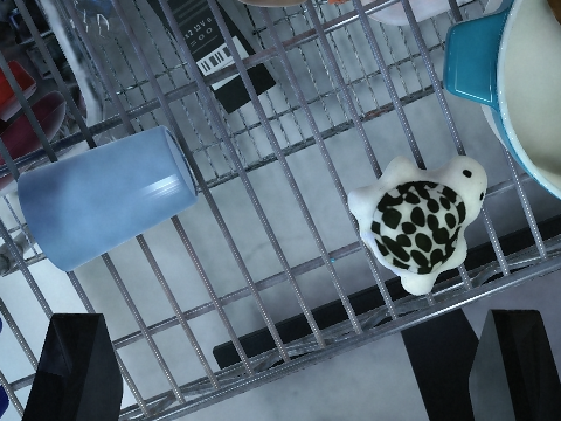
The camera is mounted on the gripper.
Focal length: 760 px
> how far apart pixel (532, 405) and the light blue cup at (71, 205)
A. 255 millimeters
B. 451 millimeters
A. 255 millimeters
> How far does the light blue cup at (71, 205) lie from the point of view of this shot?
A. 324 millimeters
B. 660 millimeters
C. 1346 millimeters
A. 324 millimeters
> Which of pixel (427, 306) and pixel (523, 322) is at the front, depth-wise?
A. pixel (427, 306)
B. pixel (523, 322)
B. pixel (523, 322)
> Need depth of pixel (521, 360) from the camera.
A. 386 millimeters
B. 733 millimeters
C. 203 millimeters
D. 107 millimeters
D. 107 millimeters
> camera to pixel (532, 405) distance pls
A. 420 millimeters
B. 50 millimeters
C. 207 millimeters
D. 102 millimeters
D. 102 millimeters
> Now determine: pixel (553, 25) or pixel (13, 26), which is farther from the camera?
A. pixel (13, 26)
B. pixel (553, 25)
A. pixel (13, 26)
